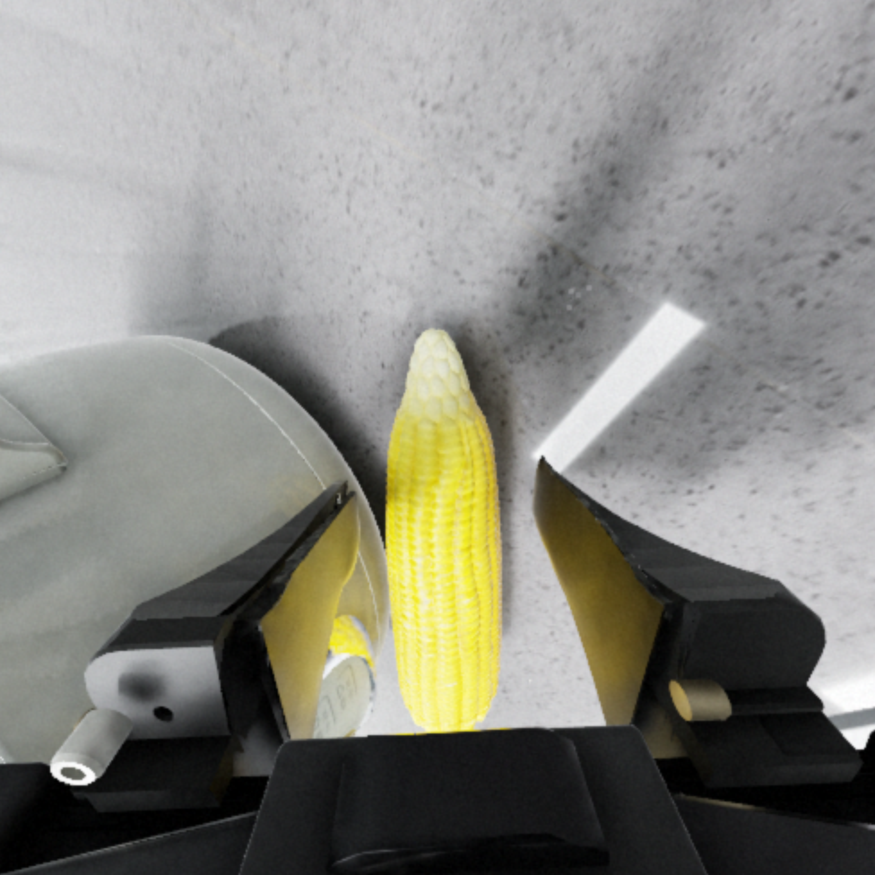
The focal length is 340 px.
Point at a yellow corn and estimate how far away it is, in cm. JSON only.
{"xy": [452, 673], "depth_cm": 13.1}
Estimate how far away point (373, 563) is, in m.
0.153
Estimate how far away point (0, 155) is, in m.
0.248
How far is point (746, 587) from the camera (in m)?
0.052
